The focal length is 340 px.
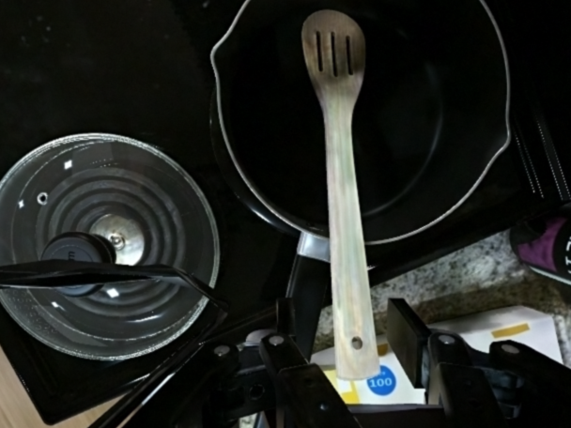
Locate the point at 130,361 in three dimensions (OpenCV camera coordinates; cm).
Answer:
(-16.0, 15.3, 35.8)

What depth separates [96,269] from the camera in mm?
93

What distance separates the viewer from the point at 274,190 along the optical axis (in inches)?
12.84

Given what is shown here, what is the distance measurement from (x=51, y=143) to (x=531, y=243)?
0.495 meters

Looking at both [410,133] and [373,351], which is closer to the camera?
[373,351]

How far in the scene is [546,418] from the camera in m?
0.105

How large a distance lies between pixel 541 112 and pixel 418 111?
0.126 m

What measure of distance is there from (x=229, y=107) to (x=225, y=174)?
0.066 metres

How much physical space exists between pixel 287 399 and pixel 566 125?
381 millimetres

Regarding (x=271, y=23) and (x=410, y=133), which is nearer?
(x=271, y=23)

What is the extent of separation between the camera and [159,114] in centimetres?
33.1

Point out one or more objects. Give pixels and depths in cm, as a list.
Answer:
- wooden spoon (342,207): 24.6 cm

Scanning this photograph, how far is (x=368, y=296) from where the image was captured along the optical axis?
0.224 m

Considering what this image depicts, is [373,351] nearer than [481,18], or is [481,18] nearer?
[373,351]

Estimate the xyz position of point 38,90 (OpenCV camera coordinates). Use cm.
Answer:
(-23.0, -11.5, 32.3)

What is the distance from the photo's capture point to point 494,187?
0.358 metres

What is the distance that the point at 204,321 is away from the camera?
357mm

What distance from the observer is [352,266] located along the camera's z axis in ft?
0.757
